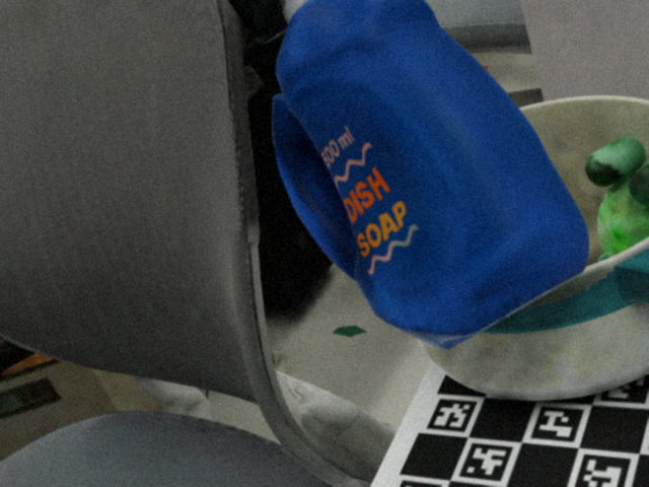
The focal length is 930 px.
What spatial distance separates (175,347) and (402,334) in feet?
3.267

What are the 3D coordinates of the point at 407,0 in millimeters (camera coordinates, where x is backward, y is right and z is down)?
(-255, 23, -66)

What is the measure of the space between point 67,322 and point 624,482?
67.3cm

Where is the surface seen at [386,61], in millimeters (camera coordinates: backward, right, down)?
(-243, 16, -47)

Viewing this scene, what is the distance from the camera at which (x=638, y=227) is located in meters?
0.345

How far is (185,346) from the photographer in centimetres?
81.7

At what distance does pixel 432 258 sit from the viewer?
244 millimetres

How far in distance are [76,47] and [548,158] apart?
56.2cm

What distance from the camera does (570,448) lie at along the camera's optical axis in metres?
0.317

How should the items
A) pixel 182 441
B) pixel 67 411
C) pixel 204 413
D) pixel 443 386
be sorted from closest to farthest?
pixel 443 386
pixel 182 441
pixel 204 413
pixel 67 411

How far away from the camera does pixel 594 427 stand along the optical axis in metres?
0.320

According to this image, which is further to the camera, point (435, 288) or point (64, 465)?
point (64, 465)

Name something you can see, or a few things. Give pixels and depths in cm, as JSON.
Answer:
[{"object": "blue bottle", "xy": [401, 207], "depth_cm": 24.8}]

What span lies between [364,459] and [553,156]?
327mm

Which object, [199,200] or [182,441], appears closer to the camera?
[199,200]

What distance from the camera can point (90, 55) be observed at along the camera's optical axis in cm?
72.0

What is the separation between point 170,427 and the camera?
35.68 inches

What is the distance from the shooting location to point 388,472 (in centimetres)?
33.7
